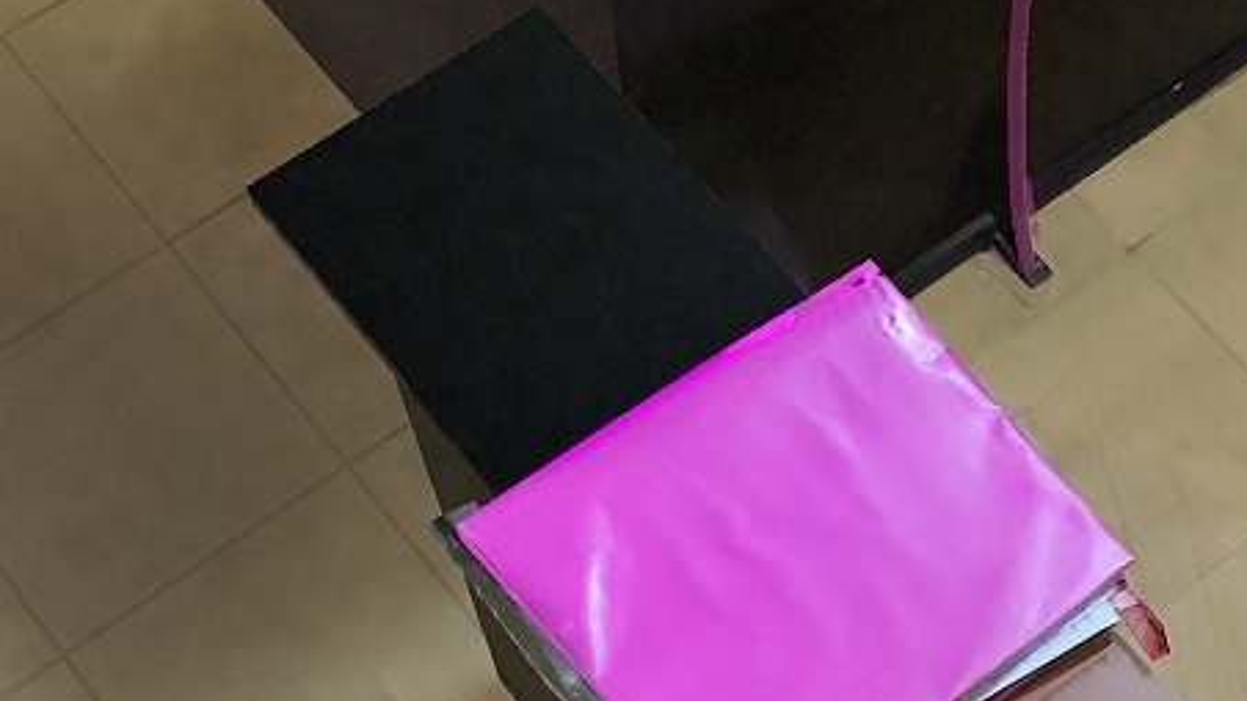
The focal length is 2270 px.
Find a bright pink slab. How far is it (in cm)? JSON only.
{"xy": [721, 534], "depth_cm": 143.0}
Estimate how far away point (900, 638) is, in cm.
142.5
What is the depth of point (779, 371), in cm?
147.0
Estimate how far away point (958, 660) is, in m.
1.433
